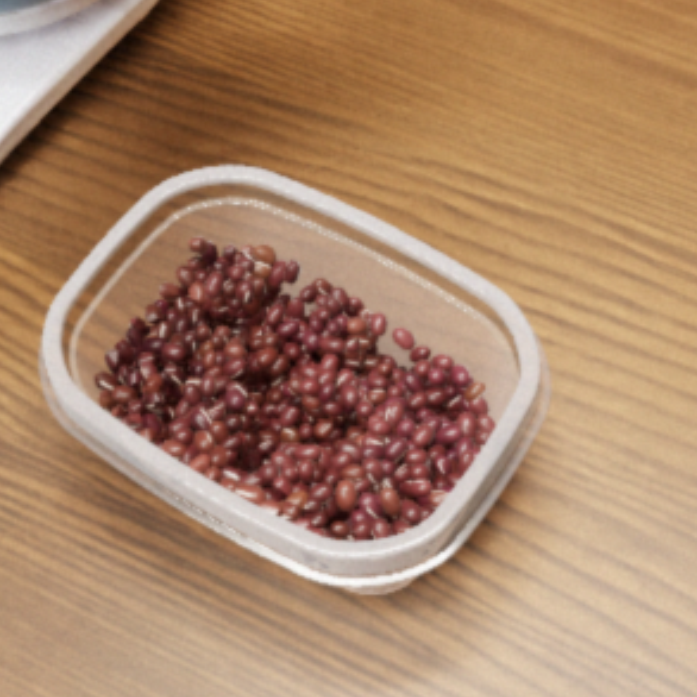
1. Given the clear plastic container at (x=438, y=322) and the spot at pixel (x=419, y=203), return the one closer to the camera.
the clear plastic container at (x=438, y=322)
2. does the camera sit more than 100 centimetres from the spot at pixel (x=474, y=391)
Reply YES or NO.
NO
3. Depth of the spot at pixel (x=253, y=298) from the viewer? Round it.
about 56 centimetres
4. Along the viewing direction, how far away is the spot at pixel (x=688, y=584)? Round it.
about 53 centimetres
